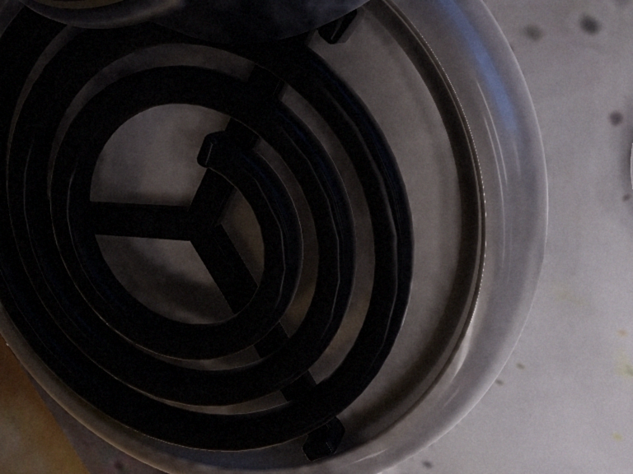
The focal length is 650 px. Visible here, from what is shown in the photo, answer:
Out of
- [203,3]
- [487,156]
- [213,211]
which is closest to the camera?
[203,3]

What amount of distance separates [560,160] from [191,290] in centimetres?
8.3

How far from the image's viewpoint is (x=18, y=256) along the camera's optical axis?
0.150m

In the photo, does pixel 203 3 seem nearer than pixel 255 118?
Yes

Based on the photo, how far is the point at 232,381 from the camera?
13.6cm

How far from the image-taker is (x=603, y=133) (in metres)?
0.117

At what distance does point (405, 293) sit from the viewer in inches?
4.69

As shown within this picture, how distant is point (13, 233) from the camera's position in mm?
143

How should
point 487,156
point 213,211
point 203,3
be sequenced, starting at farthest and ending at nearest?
point 213,211 → point 487,156 → point 203,3

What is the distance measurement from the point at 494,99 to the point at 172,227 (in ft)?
0.232

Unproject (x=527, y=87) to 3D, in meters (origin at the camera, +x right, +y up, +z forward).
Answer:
(0.038, 0.027, 0.117)

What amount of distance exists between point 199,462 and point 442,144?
0.304 ft

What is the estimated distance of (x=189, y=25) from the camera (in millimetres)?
86

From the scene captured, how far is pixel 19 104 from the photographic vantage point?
0.488 ft

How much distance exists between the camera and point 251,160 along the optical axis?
12.1cm

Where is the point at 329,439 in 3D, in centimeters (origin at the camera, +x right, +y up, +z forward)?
(0.3, -4.3, 13.8)

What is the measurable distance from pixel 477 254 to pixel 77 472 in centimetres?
12.7

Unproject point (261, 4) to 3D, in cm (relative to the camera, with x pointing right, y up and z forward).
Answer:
(-0.7, 2.8, 7.8)

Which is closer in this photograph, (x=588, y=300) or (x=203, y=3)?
(x=203, y=3)

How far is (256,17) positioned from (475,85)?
45 mm

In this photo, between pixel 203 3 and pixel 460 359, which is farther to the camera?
pixel 460 359

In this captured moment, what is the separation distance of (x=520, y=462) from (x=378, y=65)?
89mm

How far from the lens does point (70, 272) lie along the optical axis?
0.141 m
